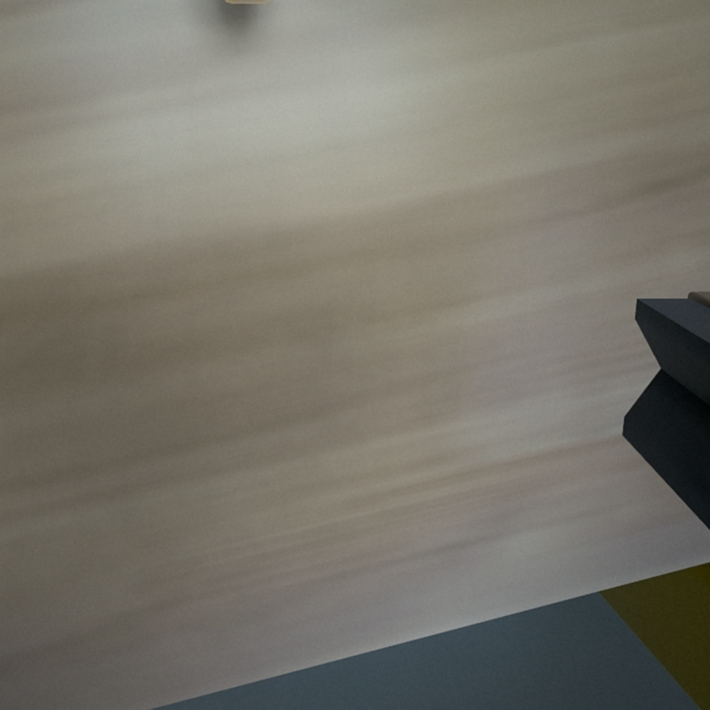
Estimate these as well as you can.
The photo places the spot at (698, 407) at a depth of 10 cm.
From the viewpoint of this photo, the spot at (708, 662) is 67 cm away.
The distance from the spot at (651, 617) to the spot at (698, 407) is 73 cm.
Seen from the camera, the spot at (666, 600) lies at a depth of 72 cm.
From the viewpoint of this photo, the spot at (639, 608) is 78 cm away.
